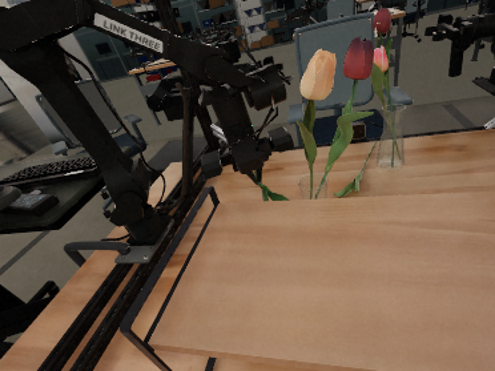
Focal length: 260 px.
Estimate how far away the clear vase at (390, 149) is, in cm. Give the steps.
True size ≈ 13.4 cm
Edges: (390, 171), (391, 111)
Apparent size = sqrt((391 - 390)^2 + (171 - 111)^2) = 60 px
Depth = focal length * true size / apparent size = 260 * 13.4 / 60 = 58.1 cm
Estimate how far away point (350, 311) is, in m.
0.217
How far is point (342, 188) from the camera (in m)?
0.586
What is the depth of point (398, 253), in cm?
25.2
